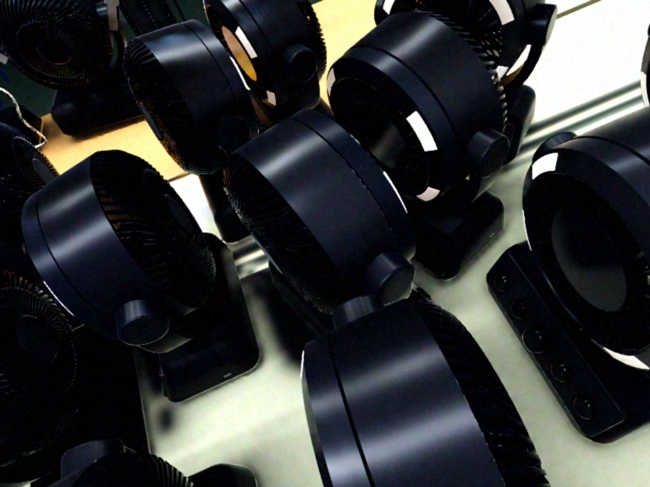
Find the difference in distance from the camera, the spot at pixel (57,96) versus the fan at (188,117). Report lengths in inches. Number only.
12.5
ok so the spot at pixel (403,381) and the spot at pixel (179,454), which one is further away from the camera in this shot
spot at pixel (179,454)
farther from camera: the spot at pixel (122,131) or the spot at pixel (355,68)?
spot at pixel (122,131)
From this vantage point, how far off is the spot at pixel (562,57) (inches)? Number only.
28.1
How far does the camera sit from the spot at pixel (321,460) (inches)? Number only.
8.4
